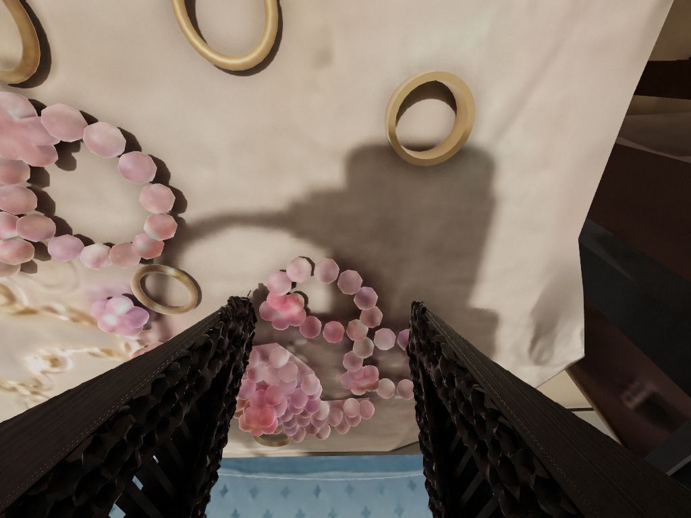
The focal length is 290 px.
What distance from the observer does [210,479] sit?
0.076 m

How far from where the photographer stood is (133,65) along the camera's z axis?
2.74 inches

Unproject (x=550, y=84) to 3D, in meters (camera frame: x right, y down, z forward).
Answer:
(0.051, -0.044, 0.072)

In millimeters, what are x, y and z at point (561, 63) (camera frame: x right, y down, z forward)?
(52, -47, 70)

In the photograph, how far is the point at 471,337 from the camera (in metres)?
0.122

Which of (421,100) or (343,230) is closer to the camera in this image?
(421,100)

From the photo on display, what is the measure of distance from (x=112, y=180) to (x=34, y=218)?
0.085ft

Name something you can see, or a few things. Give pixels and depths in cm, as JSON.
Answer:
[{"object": "gold key ring", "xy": [32, 59], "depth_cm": 6.6}, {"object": "small pink flower bead", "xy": [109, 311], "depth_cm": 10.4}]

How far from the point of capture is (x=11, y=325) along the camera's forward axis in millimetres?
119

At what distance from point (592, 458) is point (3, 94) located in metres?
0.134

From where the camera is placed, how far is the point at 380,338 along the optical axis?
0.365ft

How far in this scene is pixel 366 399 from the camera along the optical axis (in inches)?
5.69

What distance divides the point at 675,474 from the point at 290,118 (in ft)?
1.026

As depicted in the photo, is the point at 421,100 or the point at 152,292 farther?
the point at 152,292

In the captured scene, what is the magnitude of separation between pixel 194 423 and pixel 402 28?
0.356 feet

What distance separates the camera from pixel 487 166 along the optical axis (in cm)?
8.3

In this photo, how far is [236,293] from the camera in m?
0.109

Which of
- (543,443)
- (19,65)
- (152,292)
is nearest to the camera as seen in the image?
(543,443)
